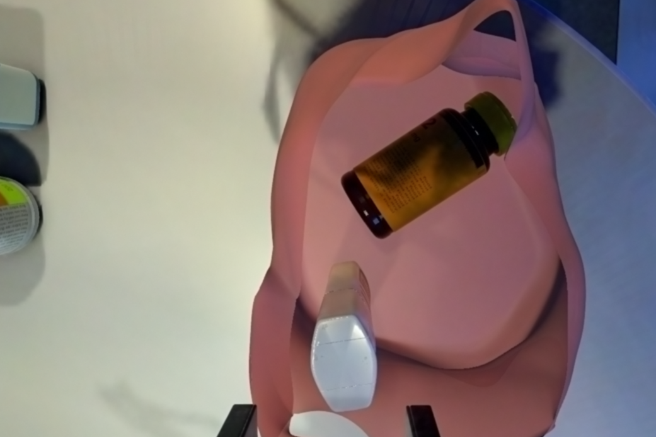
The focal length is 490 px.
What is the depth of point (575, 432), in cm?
35.5
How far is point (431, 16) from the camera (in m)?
0.33
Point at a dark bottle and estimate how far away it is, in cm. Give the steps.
Location: (388, 187)
Edge pixels: (401, 136), (443, 200)
Size in the image = √((443 − 401)² + (200 − 136)²) = 77 px
Real size ≈ 4.7 cm
Depth = focal length × real size / size in the image = 490 × 4.7 / 77 = 29.9 cm
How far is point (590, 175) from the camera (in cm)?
33.7
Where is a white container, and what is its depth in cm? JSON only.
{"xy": [346, 271], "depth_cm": 30.8}
